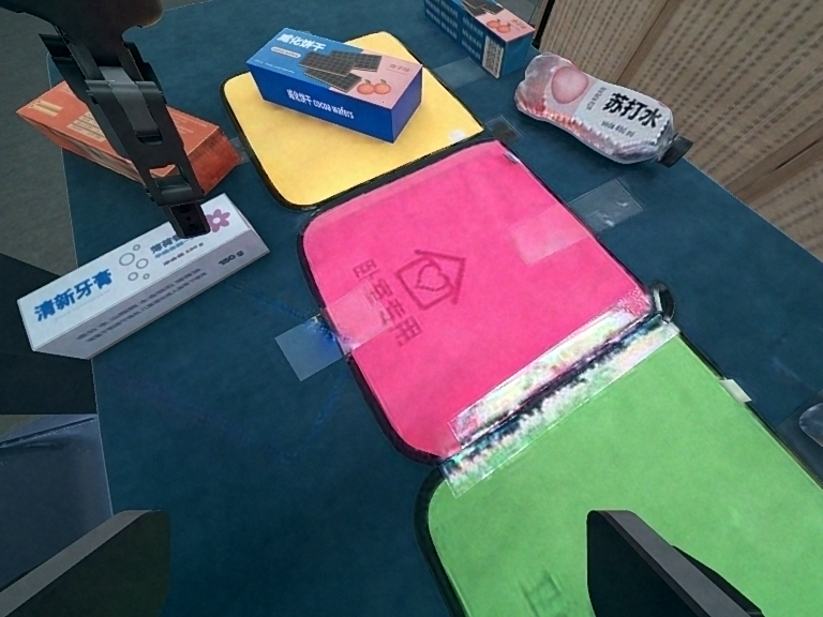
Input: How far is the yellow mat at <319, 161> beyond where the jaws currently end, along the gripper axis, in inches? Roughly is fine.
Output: 11 in
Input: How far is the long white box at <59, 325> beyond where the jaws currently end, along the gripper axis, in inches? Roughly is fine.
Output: 6 in
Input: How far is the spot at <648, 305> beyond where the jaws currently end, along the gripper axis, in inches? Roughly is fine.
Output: 8 in
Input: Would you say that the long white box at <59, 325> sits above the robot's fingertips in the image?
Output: yes
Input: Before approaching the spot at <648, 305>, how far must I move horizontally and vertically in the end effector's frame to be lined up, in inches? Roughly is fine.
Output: right by 10 in, up by 2 in
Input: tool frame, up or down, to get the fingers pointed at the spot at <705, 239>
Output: up
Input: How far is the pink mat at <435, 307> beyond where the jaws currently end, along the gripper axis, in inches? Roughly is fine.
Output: 8 in
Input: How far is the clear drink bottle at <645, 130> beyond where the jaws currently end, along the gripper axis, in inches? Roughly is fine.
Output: 9 in
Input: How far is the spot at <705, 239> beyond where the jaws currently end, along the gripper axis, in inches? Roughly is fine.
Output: 9 in
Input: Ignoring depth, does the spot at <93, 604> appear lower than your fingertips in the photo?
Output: yes
